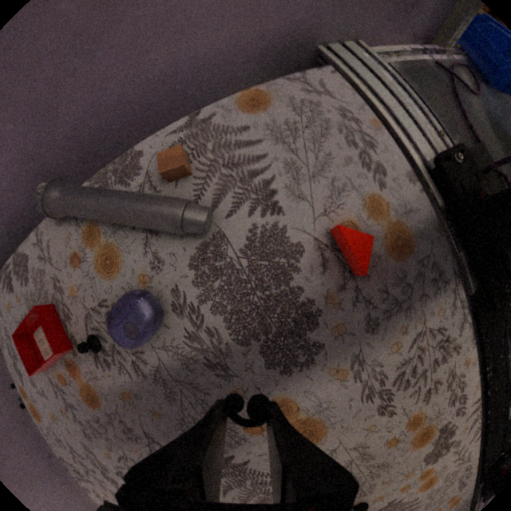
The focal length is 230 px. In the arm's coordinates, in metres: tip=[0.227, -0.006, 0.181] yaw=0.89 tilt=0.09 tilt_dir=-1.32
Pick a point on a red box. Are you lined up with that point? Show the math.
Red box: pixel (51, 345)
Spot straight below the gripper: (255, 367)
Offset right in the image: about -0.232 m
Offset up in the image: about 0.000 m
Image right, in the arm's axes = (cos(yaw), sin(yaw)) = (cos(0.89), sin(0.89)) = (0.629, 0.777)
Image up, in the arm's axes = (-sin(yaw), cos(yaw)) = (-0.777, 0.629)
Move = offset right * image right + offset up * image up = -0.232 * (0.629, 0.777) + 0.000 * (-0.777, 0.629) = (-0.146, -0.180) m
New position = tip + move = (0.227, -0.006) + (-0.146, -0.180) = (0.081, -0.186) m
Distance to move = sqrt((-0.146)^2 + (-0.180)^2) = 0.232 m
Lined up (within 0.02 m)? 0.232 >= 0.02, so no
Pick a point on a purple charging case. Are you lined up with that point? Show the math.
Purple charging case: pixel (130, 315)
Spot straight below the gripper: (255, 367)
Offset right in the image: about -0.109 m
Offset up in the image: about 0.051 m
Image right, in the arm's axes = (cos(yaw), sin(yaw)) = (cos(0.89), sin(0.89)) = (0.629, 0.777)
Image up, in the arm's axes = (-sin(yaw), cos(yaw)) = (-0.777, 0.629)
Move = offset right * image right + offset up * image up = -0.109 * (0.629, 0.777) + 0.051 * (-0.777, 0.629) = (-0.108, -0.053) m
New position = tip + move = (0.227, -0.006) + (-0.108, -0.053) = (0.119, -0.059) m
Distance to move = sqrt((-0.108)^2 + (-0.053)^2) = 0.120 m
Lined up (within 0.02 m)? 0.120 >= 0.02, so no
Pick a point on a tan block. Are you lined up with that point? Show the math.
Tan block: pixel (172, 159)
Spot straight below the gripper: (255, 367)
Offset right in the image: about -0.076 m
Offset up in the image: about 0.193 m
Image right, in the arm's axes = (cos(yaw), sin(yaw)) = (cos(0.89), sin(0.89)) = (0.629, 0.777)
Image up, in the arm's axes = (-sin(yaw), cos(yaw)) = (-0.777, 0.629)
Move = offset right * image right + offset up * image up = -0.076 * (0.629, 0.777) + 0.193 * (-0.777, 0.629) = (-0.198, 0.062) m
New position = tip + move = (0.227, -0.006) + (-0.198, 0.062) = (0.029, 0.056) m
Distance to move = sqrt((-0.198)^2 + 0.062^2) = 0.207 m
Lined up (within 0.02 m)? 0.207 >= 0.02, so no
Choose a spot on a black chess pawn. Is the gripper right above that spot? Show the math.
Black chess pawn: pixel (94, 342)
Spot straight below the gripper: (255, 367)
Offset right in the image: about -0.178 m
Offset up in the image: about 0.007 m
Image right, in the arm's axes = (cos(yaw), sin(yaw)) = (cos(0.89), sin(0.89)) = (0.629, 0.777)
Image up, in the arm's axes = (-sin(yaw), cos(yaw)) = (-0.777, 0.629)
Move = offset right * image right + offset up * image up = -0.178 * (0.629, 0.777) + 0.007 * (-0.777, 0.629) = (-0.117, -0.134) m
New position = tip + move = (0.227, -0.006) + (-0.117, -0.134) = (0.110, -0.140) m
Distance to move = sqrt((-0.117)^2 + (-0.134)^2) = 0.178 m
Lined up (within 0.02 m)? 0.178 >= 0.02, so no
